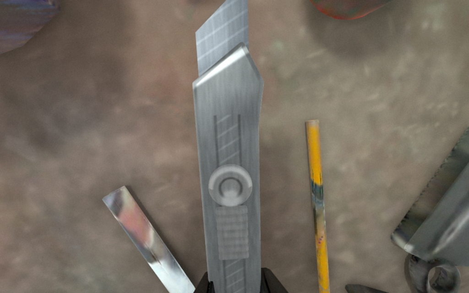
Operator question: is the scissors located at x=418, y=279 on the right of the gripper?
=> Yep.
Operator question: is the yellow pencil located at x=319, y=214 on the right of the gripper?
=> Yep.
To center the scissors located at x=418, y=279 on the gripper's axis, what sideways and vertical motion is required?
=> Right 5.4 inches, then down 1.9 inches.
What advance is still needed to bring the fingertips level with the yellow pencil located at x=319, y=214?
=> 1.9 inches.
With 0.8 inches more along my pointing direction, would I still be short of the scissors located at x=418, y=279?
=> Yep.
